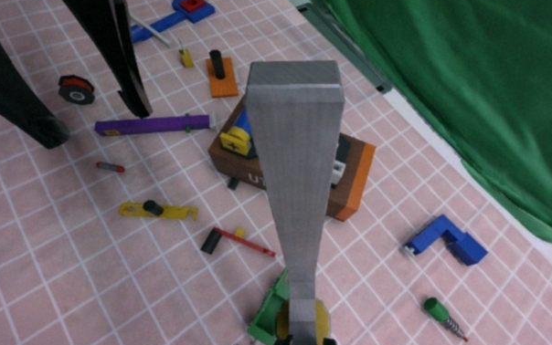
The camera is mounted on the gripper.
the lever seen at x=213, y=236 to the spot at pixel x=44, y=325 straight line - 200 mm
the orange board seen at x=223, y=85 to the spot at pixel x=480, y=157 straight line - 480 mm
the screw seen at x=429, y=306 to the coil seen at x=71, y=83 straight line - 599 mm
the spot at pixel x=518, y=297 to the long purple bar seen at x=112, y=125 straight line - 658 mm
